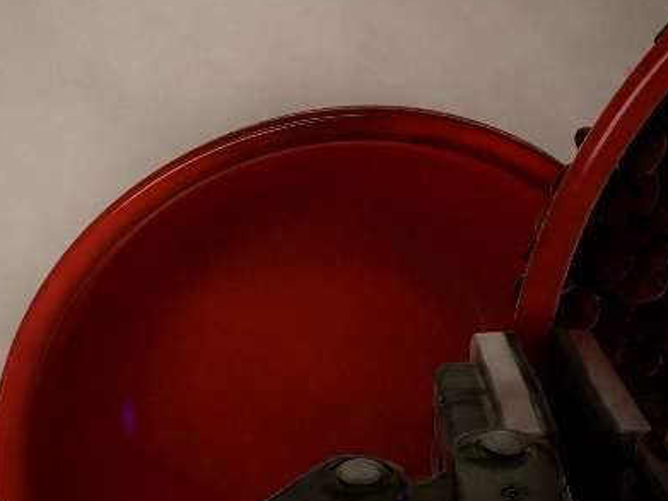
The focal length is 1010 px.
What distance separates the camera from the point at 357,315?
0.285m

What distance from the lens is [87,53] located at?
256 millimetres

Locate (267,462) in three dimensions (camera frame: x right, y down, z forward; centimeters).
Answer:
(-1.9, 6.2, 29.4)

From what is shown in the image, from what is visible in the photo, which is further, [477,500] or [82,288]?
[82,288]

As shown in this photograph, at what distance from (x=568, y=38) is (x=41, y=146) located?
14.5 cm

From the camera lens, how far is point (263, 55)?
0.265 m

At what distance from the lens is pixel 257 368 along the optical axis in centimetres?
28.5

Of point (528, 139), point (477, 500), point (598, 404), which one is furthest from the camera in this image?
point (528, 139)

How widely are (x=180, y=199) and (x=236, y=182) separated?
18 millimetres

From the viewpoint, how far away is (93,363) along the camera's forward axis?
0.255 meters

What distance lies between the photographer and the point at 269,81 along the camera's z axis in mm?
267

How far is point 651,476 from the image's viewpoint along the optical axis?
11.6 centimetres

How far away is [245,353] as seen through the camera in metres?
0.283

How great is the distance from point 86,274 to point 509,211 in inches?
4.16

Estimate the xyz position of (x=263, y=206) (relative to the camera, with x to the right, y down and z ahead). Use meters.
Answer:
(-0.019, -0.012, 0.266)

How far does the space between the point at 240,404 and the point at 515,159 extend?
114 millimetres

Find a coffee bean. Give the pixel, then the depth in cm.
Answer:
(644, 260), 19.2 cm

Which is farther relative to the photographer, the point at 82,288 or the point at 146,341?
the point at 146,341

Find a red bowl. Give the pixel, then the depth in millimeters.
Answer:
[566, 224], 154 millimeters
